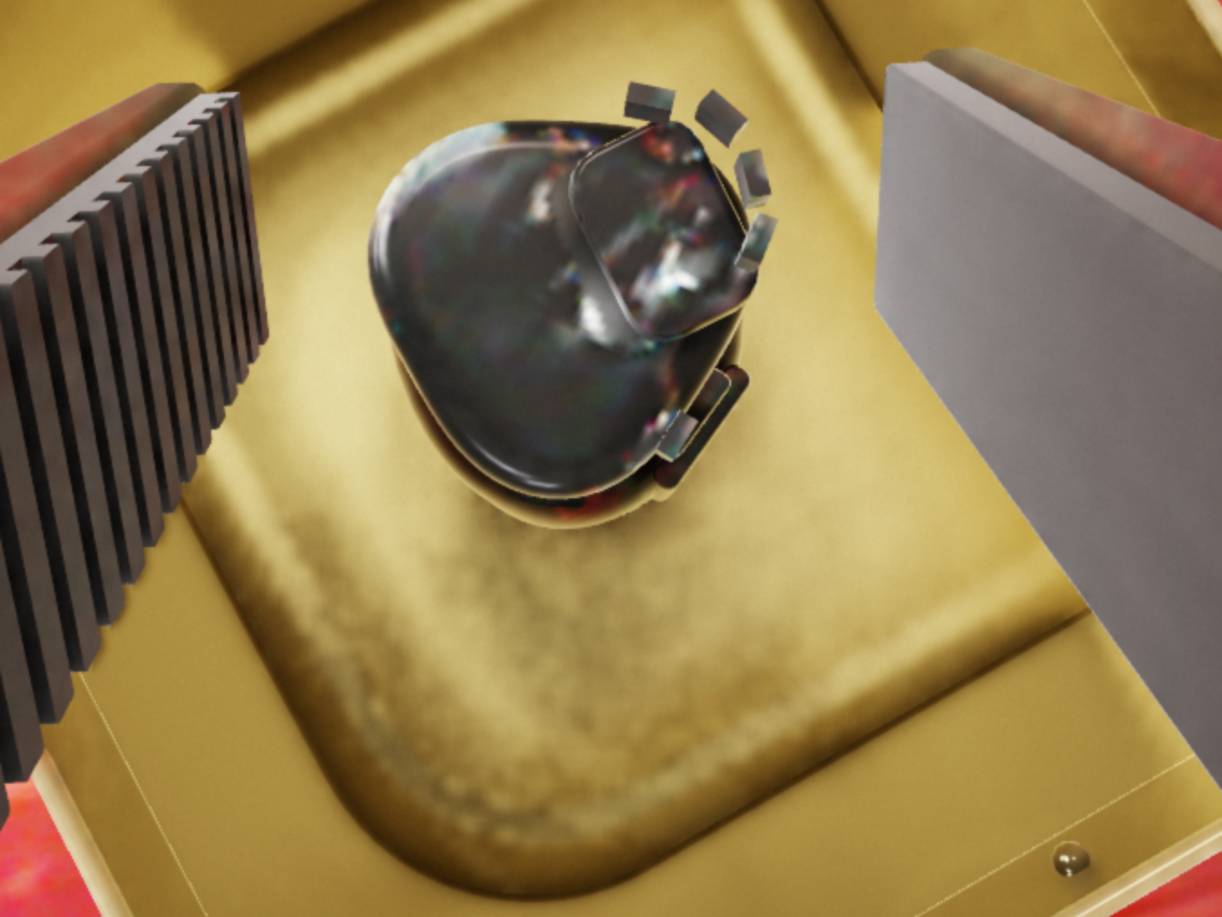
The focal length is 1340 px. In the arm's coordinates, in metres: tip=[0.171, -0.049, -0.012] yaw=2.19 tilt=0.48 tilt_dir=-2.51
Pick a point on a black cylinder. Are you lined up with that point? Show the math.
Black cylinder: pixel (547, 381)
Where the gripper would land: (566, 251)
Gap right in the picture ≈ -0.003 m
Gap up in the picture ≈ -0.013 m
Picture right, in the arm's axes = (cos(yaw), sin(yaw)) = (cos(2.19), sin(2.19)) = (-0.580, 0.814)
Picture up, in the arm's axes = (-sin(yaw), cos(yaw)) = (-0.814, -0.580)
Move = gap right × picture right + gap up × picture up = -0.003 × (-0.580, 0.814) + (-0.013) × (-0.814, -0.580) = (0.012, 0.005) m
Target = tip + move = (0.171, -0.049) + (0.012, 0.005) = (0.183, -0.044) m
Distance to move = √(0.012² + 0.005²) = 0.013 m
Lined up (within 0.02 m)? 0.013 < 0.02, so yes
